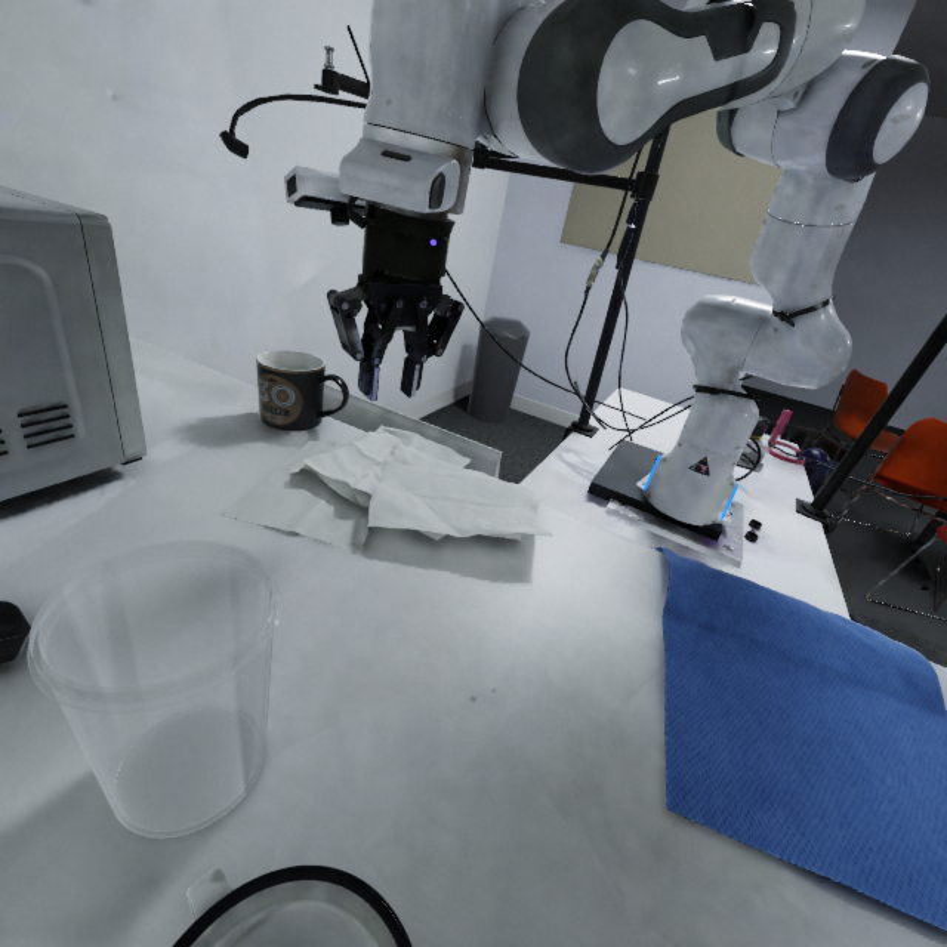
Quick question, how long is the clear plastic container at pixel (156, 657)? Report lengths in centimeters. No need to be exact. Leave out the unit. 15
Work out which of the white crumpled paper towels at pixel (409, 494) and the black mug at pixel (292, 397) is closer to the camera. white crumpled paper towels
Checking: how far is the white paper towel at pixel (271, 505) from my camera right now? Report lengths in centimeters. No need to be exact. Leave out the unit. 52
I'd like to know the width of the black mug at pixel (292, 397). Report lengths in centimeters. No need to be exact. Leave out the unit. 12
